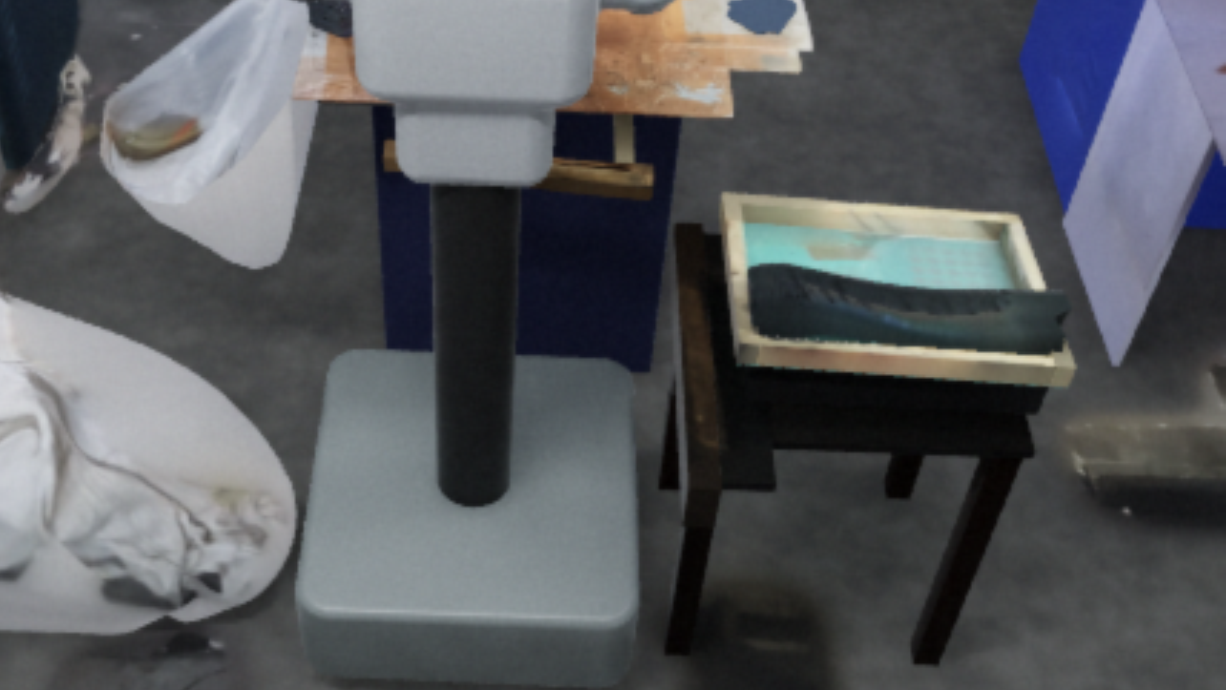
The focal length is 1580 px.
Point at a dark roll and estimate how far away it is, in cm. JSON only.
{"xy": [1032, 319], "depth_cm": 229.8}
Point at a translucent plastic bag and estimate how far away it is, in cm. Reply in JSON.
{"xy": [210, 193], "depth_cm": 261.6}
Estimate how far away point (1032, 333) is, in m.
2.301
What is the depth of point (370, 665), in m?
2.674
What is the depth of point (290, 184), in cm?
260.3
